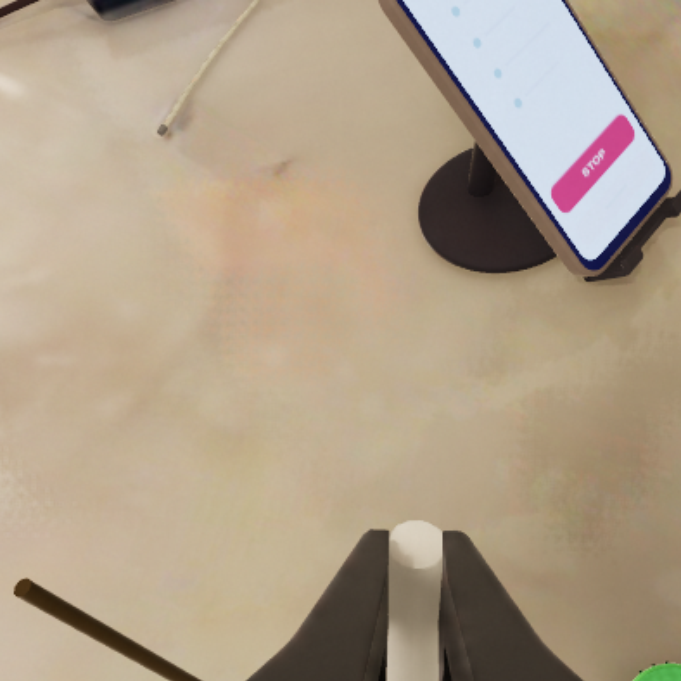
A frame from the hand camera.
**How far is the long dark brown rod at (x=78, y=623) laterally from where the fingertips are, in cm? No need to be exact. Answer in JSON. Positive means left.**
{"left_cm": 7}

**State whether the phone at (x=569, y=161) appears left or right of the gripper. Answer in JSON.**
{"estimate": "right"}

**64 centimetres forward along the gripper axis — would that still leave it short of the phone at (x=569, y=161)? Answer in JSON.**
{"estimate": false}

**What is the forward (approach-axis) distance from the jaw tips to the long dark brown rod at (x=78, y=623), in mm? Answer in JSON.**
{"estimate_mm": 33}

